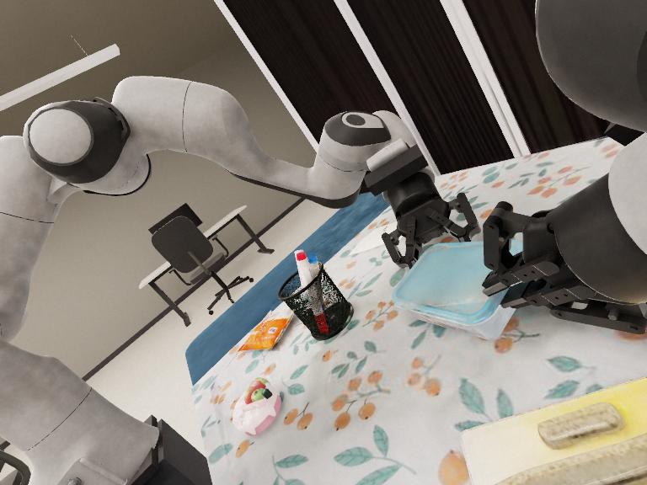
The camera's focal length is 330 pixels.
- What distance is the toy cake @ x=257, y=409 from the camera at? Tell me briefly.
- 43.2 cm.
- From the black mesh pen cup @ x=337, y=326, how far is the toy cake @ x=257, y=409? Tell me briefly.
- 16.5 cm
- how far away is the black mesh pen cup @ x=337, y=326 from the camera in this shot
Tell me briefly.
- About 52.2 cm from the camera.
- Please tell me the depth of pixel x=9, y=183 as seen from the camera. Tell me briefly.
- 44.3 cm, roughly.
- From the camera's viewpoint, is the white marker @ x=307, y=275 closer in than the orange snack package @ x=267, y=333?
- Yes
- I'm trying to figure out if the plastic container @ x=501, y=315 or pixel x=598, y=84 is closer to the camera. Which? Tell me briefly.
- Pixel x=598, y=84 is in front.
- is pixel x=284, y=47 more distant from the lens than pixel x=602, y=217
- Yes
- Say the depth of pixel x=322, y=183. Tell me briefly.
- Somewhere near 59.8 cm.
